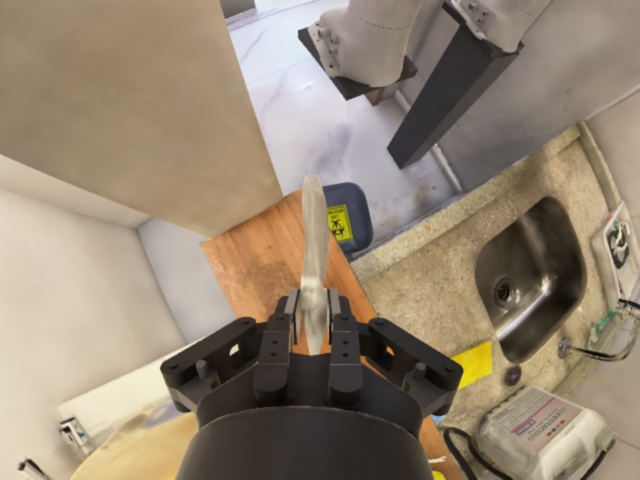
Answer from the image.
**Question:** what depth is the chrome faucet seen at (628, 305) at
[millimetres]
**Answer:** 274mm

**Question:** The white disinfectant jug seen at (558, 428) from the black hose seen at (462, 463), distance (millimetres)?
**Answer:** 198mm

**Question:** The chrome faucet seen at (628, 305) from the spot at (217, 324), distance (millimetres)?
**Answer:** 1518mm

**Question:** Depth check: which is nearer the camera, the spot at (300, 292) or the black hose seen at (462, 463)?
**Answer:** the spot at (300, 292)

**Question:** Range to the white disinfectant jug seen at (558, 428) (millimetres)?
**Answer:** 284mm

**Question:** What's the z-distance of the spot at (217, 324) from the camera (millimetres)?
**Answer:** 1292mm

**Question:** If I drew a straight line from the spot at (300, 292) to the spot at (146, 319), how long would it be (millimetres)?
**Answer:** 1182mm

